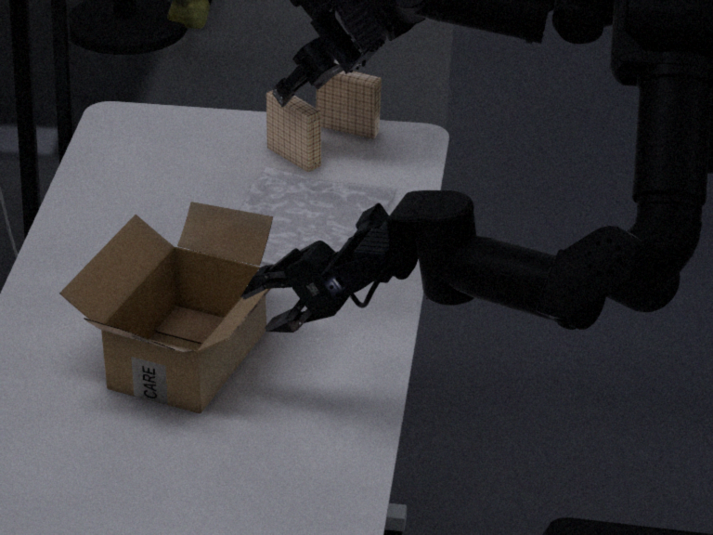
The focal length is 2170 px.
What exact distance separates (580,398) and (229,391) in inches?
58.45

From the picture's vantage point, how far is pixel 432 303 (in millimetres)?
4538

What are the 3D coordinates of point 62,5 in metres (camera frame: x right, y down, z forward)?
(-0.596, -0.532, 4.410)

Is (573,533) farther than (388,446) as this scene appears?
Yes

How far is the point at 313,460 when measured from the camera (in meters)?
2.799

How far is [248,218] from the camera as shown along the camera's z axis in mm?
3006

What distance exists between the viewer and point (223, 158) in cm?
344.1

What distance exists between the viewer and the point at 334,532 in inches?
105.49

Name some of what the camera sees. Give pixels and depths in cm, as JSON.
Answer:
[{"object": "brown cardboard box", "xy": [173, 327], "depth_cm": 303.4}]

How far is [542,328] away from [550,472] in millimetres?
475

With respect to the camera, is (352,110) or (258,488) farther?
(352,110)

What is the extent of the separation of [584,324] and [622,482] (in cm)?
156.5

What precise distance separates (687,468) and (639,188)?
1.697 metres

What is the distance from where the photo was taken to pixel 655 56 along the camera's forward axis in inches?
98.71

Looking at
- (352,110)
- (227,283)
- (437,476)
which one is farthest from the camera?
(437,476)

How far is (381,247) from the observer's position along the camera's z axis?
8.718 feet

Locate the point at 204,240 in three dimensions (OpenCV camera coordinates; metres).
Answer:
(-0.211, -0.038, 3.020)

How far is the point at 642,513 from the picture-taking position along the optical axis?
3.981 meters
